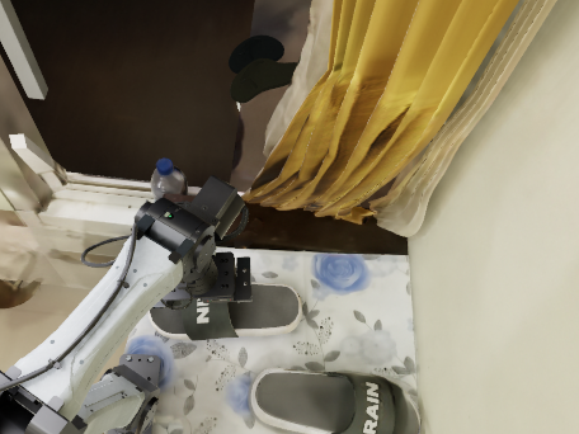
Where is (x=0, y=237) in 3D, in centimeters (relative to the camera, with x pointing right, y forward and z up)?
(-80.6, 132.1, -5.8)

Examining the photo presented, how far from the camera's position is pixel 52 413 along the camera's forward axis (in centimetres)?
39.6

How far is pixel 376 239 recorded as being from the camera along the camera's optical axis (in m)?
1.042

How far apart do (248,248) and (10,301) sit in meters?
1.046

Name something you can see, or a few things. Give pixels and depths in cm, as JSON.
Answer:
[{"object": "clear water bottle", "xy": [170, 184], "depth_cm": 102.9}, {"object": "grey slide", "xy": [333, 402], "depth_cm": 84.7}]

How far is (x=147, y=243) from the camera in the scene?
1.651 feet

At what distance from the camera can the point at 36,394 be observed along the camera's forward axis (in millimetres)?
404

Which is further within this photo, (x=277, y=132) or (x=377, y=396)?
(x=277, y=132)

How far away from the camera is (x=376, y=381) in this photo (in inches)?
32.94

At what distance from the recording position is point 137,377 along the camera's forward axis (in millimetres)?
710

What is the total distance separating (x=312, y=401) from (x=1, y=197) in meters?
0.850

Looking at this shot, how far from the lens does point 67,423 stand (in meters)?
0.396

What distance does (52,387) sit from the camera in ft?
1.344

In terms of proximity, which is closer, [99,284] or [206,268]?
[99,284]

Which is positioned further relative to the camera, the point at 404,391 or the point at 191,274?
the point at 404,391

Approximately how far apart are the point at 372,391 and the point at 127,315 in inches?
19.28

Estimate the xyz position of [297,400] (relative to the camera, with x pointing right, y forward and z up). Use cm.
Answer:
(1.3, 83.8, -30.9)

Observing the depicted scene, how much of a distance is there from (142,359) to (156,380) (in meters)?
0.043
